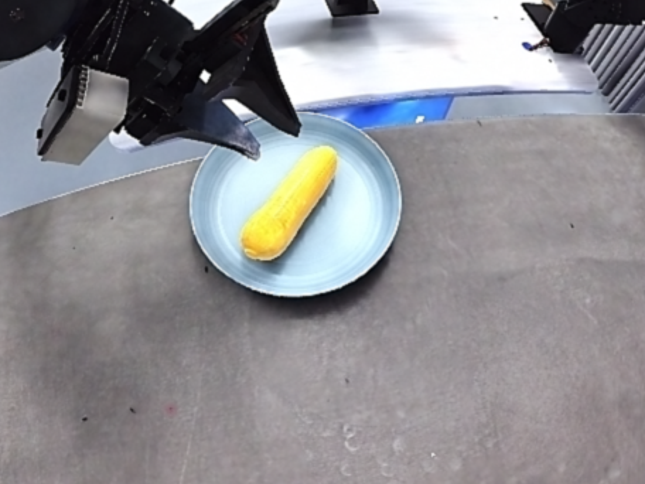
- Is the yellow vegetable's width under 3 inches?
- Yes
